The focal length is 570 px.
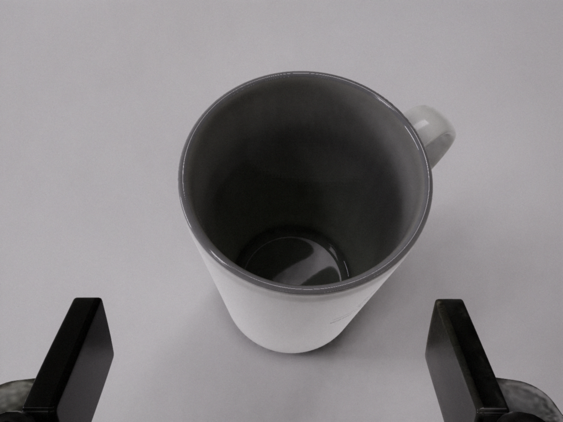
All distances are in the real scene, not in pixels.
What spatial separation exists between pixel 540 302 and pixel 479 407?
8.35 inches

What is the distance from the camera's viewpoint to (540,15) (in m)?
0.394

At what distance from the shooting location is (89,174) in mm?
333

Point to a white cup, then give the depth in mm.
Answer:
(273, 180), 263 mm

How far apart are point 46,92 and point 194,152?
20.7 cm

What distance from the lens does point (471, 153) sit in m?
0.345

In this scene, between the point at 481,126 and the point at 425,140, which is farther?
the point at 481,126

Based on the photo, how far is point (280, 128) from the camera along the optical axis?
23.0 centimetres

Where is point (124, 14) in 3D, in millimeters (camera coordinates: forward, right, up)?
(386, -106, 132)

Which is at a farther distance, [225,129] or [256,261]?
[256,261]

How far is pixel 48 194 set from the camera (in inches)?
12.86

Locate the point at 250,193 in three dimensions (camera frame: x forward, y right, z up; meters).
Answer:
(0.262, -0.014, 0.008)

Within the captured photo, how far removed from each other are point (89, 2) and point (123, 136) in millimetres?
113

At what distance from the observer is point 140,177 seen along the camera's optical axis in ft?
1.092

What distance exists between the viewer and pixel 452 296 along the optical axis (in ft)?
1.005

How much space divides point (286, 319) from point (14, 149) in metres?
0.221

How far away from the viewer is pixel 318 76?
0.207m
